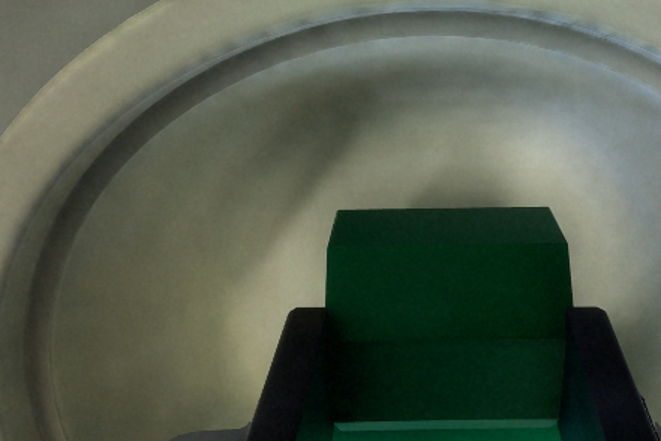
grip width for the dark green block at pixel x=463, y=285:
0.037 m
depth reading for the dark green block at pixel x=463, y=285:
0.110 m
